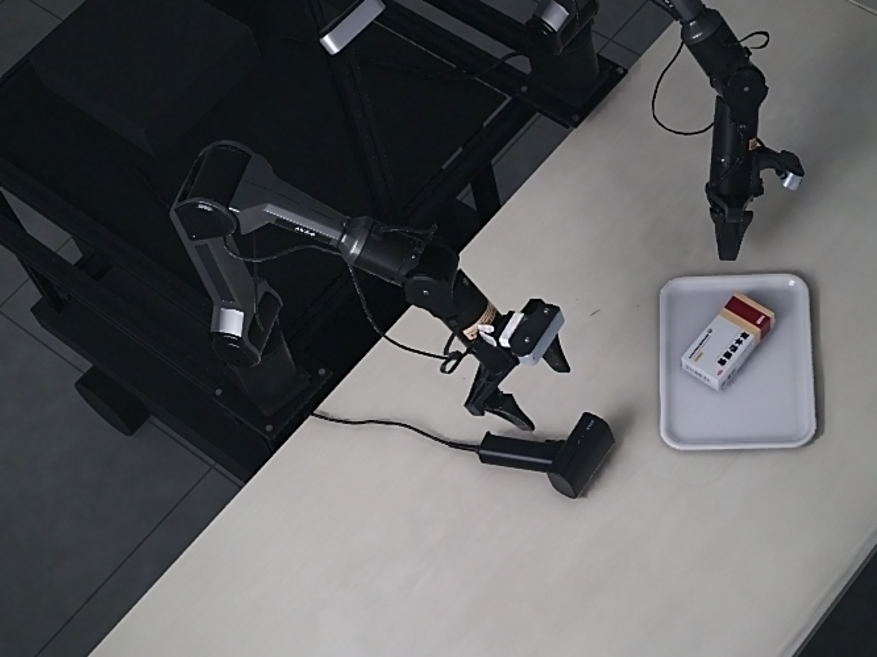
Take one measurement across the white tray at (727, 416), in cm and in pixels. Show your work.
Actual size ≈ 19.6 cm
Opposite edges: (659, 363), (812, 360)
Size in the image = √((812 - 659)² + (363 - 360)²) = 153 px
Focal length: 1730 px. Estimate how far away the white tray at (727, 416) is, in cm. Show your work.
Distance = focal length · actual size / size in the image = 1730 · 19.6 / 153 = 221.6 cm
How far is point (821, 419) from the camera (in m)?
2.204
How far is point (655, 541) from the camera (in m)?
2.148
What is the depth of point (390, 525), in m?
2.205
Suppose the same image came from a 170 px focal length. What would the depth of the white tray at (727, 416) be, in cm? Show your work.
Distance = focal length · actual size / size in the image = 170 · 19.6 / 153 = 21.8 cm
